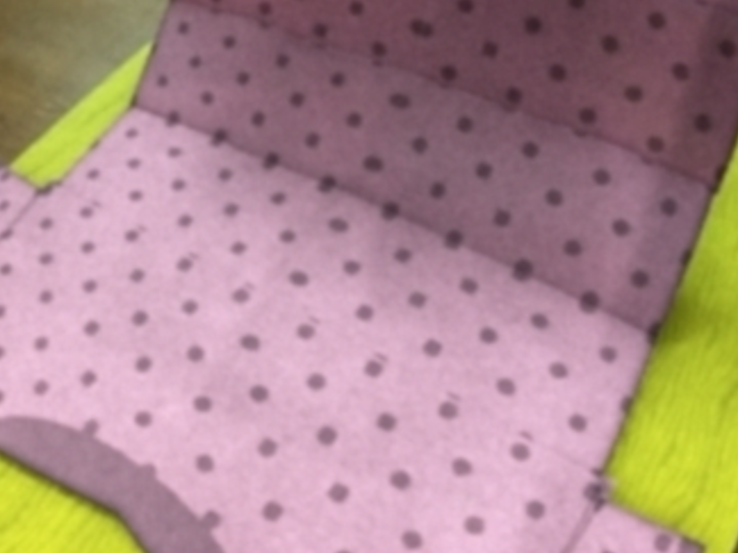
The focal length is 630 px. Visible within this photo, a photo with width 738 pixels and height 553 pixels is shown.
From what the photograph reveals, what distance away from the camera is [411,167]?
31.8 centimetres

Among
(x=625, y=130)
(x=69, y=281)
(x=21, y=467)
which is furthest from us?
(x=69, y=281)

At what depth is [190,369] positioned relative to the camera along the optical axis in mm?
278

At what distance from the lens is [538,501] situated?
0.244m

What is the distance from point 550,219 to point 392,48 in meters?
0.120

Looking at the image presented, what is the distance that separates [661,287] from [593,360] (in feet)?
0.156

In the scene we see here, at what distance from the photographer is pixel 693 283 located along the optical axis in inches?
11.72

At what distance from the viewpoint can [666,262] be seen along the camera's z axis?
0.911 feet

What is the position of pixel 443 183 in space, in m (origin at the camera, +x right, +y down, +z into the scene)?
(0.037, -0.046, 0.313)

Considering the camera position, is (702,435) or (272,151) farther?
(272,151)

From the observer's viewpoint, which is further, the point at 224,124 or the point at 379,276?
the point at 224,124

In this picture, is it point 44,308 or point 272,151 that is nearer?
point 44,308

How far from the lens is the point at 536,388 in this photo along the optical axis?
0.886 feet

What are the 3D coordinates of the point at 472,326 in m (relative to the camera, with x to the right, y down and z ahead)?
(0.047, 0.023, 0.287)

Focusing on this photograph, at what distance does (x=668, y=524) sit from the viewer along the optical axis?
0.239 meters

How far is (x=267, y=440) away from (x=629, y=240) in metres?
0.186

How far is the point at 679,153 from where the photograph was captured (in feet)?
0.893

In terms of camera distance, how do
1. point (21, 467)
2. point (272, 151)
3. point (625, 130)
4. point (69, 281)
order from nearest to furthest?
point (21, 467) < point (625, 130) < point (69, 281) < point (272, 151)

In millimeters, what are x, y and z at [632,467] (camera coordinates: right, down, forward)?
(116, 84, 253)

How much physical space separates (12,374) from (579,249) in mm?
281

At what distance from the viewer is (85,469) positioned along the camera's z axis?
0.825ft

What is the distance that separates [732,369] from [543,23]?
0.618 ft

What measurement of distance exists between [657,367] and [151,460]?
0.230 meters
